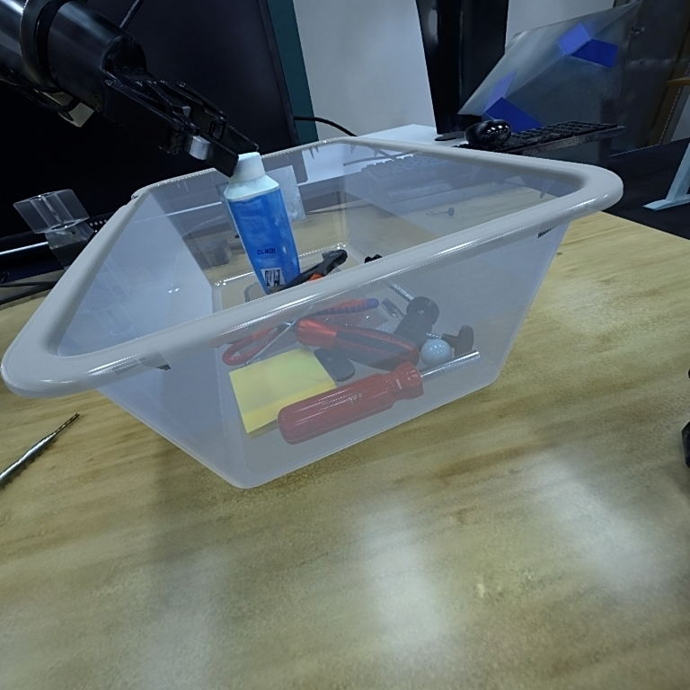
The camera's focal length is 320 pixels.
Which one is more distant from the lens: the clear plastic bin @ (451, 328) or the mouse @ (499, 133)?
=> the mouse
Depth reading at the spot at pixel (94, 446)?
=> around 10.4 inches
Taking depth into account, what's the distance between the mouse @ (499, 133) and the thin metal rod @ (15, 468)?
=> around 29.2 inches
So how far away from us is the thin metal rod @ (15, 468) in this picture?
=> around 9.9 inches
